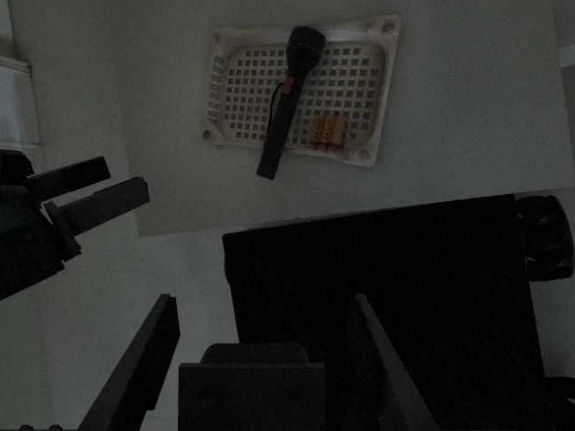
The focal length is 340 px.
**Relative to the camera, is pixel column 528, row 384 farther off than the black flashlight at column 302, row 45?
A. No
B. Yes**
B. Yes

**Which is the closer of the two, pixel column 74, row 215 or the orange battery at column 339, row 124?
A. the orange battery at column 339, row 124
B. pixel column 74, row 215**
B. pixel column 74, row 215

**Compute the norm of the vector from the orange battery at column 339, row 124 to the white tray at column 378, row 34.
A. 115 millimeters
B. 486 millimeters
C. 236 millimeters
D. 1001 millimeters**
A. 115 millimeters

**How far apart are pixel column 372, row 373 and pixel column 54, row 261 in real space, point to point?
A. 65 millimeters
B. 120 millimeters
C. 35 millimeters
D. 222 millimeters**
D. 222 millimeters

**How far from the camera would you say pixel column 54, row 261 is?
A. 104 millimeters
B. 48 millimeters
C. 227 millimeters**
C. 227 millimeters

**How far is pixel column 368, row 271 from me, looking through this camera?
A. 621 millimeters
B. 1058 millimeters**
A. 621 millimeters

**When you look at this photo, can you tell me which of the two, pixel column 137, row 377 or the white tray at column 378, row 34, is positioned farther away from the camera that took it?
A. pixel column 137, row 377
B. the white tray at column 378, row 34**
B. the white tray at column 378, row 34

